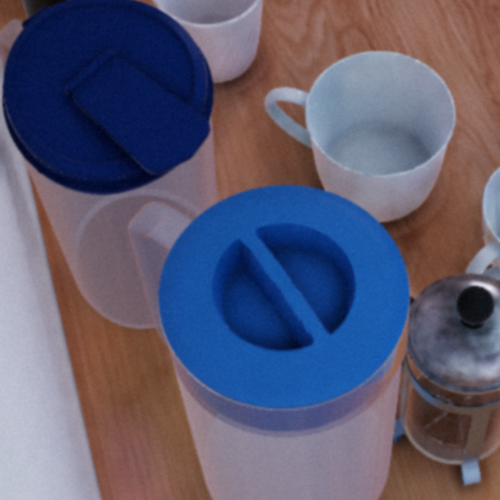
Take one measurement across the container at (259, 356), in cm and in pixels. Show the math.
Actual size ≈ 12.6 cm
Opposite edges: (180, 388), (408, 321)
Apparent size = √((408 − 180)² + (388 − 321)²) = 238 px
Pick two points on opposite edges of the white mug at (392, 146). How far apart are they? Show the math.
Actual size ≈ 11.2 cm
Opposite edges: (331, 65), (428, 194)
Apparent size = √((428 − 331)² + (194 − 65)²) = 161 px
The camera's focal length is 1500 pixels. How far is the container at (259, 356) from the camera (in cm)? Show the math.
Depth = focal length × actual size ÷ apparent size = 1500 × 12.6 ÷ 238 = 79.4 cm
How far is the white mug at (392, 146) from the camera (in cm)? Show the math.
Depth = focal length × actual size ÷ apparent size = 1500 × 11.2 ÷ 161 = 104.3 cm
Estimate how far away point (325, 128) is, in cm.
107.2
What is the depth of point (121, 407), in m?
1.005
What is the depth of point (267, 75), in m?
1.127
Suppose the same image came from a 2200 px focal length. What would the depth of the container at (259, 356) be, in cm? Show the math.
Depth = focal length × actual size ÷ apparent size = 2200 × 12.6 ÷ 238 = 116.5 cm
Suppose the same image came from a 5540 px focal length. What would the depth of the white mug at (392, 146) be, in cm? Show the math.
Depth = focal length × actual size ÷ apparent size = 5540 × 11.2 ÷ 161 = 385.4 cm
